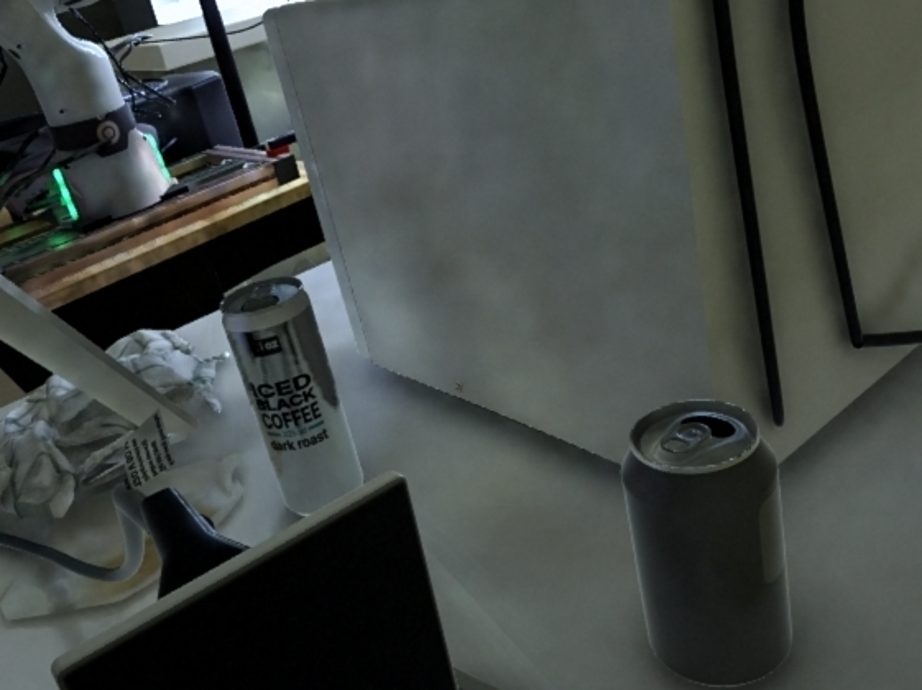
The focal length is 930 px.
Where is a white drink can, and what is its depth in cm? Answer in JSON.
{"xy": [252, 327], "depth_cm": 56.5}
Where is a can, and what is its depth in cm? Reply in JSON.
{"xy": [702, 457], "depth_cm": 38.6}
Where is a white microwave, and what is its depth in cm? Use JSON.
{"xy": [525, 122], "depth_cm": 51.1}
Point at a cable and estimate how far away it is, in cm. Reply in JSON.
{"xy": [132, 526], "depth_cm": 37.6}
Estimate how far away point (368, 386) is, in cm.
78.5
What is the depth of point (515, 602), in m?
0.510
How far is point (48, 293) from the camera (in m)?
1.243
